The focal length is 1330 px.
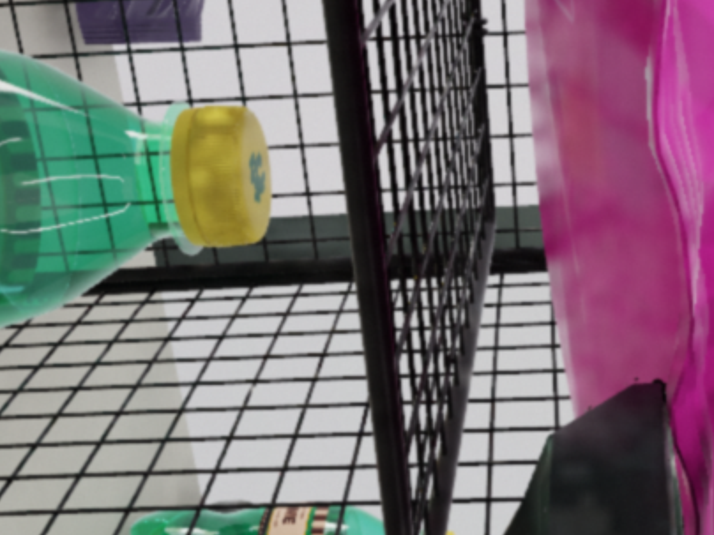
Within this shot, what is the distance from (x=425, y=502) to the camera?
178mm

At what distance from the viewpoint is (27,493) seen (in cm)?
54.4

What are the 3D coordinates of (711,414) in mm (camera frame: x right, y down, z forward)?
(28, 12, 102)

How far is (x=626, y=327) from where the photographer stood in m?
0.118

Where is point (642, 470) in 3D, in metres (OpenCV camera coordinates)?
(0.016, 0.012, 0.074)

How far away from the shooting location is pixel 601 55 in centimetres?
11.3

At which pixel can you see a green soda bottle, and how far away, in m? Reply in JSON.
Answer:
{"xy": [48, 205], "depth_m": 0.274}

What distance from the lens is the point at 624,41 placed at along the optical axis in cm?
10.7

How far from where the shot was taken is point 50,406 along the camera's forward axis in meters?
0.570

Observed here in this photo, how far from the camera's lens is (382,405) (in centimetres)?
15.1

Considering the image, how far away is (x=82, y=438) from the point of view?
1.970ft
